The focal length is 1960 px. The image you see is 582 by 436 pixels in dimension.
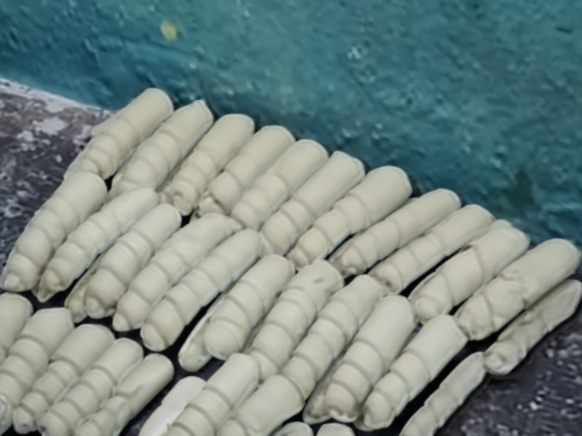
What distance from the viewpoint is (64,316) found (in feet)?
3.497

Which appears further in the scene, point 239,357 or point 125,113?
point 125,113

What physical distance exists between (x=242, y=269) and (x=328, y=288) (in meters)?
0.052

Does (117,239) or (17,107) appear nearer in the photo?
(117,239)

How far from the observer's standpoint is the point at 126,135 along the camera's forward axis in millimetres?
1164

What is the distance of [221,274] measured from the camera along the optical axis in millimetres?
1073

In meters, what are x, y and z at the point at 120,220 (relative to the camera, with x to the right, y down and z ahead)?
(-0.097, 0.002, 1.109)

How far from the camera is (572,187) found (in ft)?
3.627

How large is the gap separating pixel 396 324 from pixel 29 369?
0.196 metres

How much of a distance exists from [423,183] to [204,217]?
0.461 ft

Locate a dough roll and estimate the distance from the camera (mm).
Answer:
(158, 154), 1149 mm

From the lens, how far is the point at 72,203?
1.112 m

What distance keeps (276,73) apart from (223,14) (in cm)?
4.7

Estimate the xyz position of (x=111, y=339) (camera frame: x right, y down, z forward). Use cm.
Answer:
(-9.8, 6.6, 106.0)

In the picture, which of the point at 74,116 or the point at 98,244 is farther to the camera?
the point at 74,116

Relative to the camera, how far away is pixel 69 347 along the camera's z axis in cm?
104.7

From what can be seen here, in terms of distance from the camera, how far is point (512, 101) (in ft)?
3.561

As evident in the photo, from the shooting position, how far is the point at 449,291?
3.491 ft
